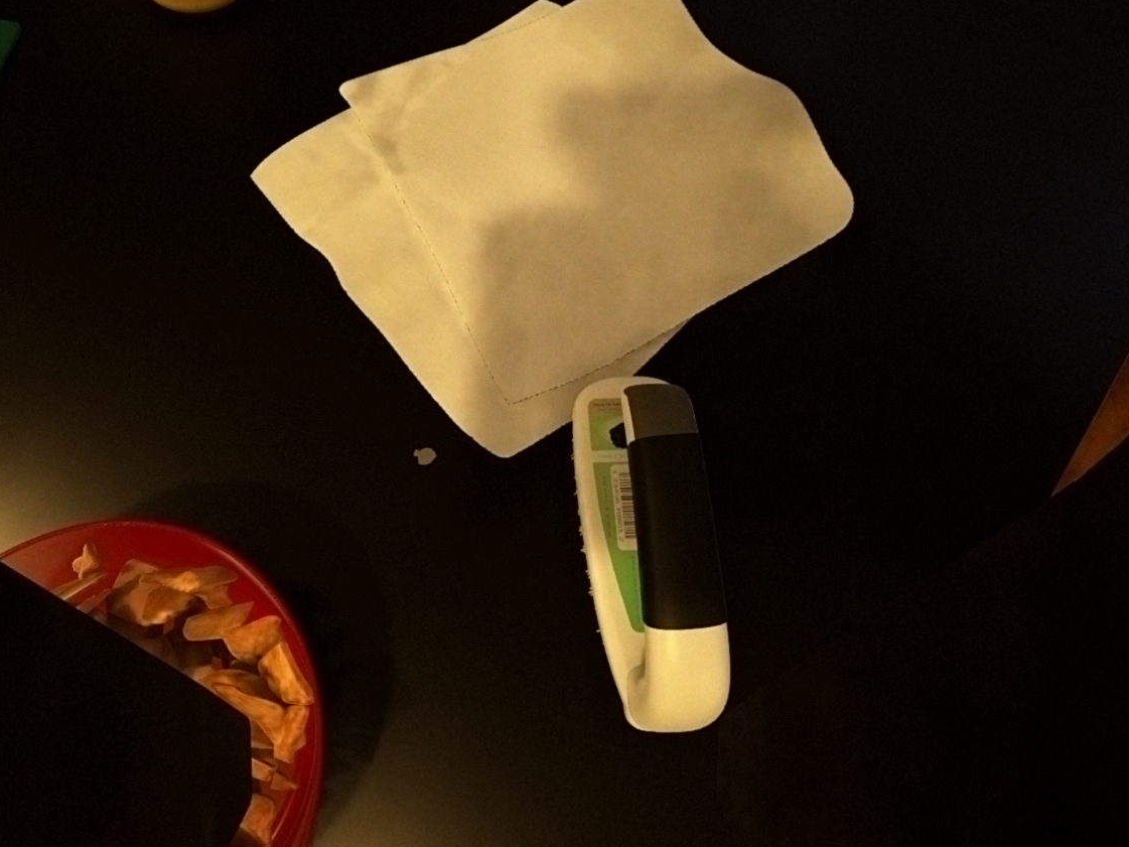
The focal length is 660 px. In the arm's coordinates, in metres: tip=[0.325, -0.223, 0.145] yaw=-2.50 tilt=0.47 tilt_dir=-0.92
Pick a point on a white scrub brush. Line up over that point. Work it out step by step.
White scrub brush: at (648, 429)
Going straight down, the gripper lands at: (491, 695)
Error right in the image ≈ 0.042 m
Error up in the image ≈ 0.067 m
Image right, in the arm's axes = (cos(yaw), sin(yaw)) = (cos(-2.50), sin(-2.50)) = (-0.801, -0.598)
Image up, in the arm's axes = (-sin(yaw), cos(yaw)) = (0.598, -0.801)
Move = error right × image right + error up × image up = 0.042 × (-0.801, -0.598) + 0.067 × (0.598, -0.801) = (0.006, -0.079) m
Target = tip + move = (0.325, -0.223) + (0.006, -0.079) = (0.331, -0.302) m
Length of the move = √(0.006² + (-0.079)²) = 0.079 m
Lined up already (within 0.02 m)? 0.079 ≥ 0.02, so no
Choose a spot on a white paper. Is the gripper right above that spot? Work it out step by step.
White paper: at (490, 162)
Going straight down, the gripper lands at: (491, 695)
Error right in the image ≈ -0.001 m
Error up in the image ≈ 0.206 m
Image right, in the arm's axes = (cos(yaw), sin(yaw)) = (cos(-2.50), sin(-2.50)) = (-0.801, -0.598)
Image up, in the arm's axes = (-sin(yaw), cos(yaw)) = (0.598, -0.801)
Move = error right × image right + error up × image up = -0.001 × (-0.801, -0.598) + 0.206 × (0.598, -0.801) = (0.124, -0.164) m
Target = tip + move = (0.325, -0.223) + (0.124, -0.164) = (0.449, -0.387) m
Length of the move = √(0.124² + (-0.164)²) = 0.206 m
Lined up (within 0.02 m)? 0.206 ≥ 0.02, so no
